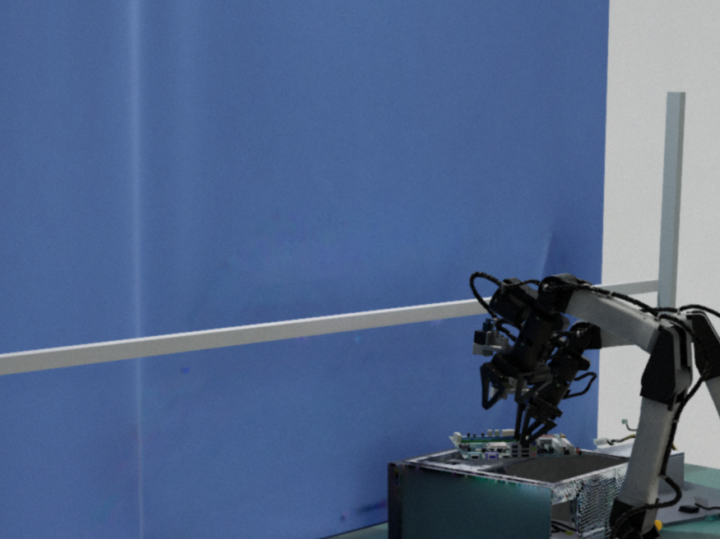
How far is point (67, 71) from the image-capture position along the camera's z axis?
9.599 ft

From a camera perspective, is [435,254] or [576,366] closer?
[576,366]

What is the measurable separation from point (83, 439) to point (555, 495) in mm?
899

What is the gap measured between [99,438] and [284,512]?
555 millimetres

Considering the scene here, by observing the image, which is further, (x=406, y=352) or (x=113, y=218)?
(x=406, y=352)

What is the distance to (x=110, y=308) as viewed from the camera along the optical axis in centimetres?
302.8

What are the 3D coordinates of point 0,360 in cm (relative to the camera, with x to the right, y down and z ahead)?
(-55.0, 13.9, 270.5)

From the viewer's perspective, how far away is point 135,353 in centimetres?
291.7

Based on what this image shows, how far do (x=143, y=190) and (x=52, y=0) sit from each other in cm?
39.2

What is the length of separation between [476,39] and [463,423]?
0.83m

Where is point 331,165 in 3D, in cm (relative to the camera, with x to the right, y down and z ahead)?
(-5.7, -20.5, 348.9)

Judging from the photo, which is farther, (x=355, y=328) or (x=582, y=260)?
(x=582, y=260)

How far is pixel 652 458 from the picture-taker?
3.11 meters

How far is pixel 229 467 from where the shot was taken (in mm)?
3345

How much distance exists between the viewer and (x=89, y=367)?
2.99m

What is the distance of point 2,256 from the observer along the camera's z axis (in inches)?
110.27

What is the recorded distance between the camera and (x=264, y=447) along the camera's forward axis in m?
3.40
